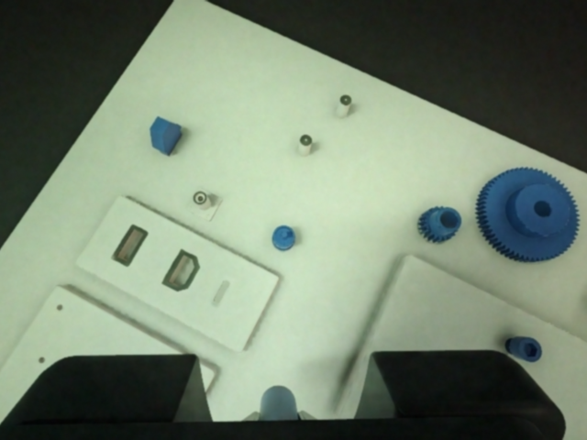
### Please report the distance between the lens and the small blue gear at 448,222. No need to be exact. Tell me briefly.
The depth is 23 cm.

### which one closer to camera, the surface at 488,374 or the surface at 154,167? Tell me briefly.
The surface at 488,374 is nearer.

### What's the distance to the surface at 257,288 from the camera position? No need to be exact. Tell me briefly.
I'd say 22 cm.

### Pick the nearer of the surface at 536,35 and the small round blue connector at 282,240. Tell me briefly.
The small round blue connector at 282,240 is closest.

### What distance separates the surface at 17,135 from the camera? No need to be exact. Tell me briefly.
The surface at 17,135 sits about 25 cm away.

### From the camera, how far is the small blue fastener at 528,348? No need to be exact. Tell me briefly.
20 cm or so.

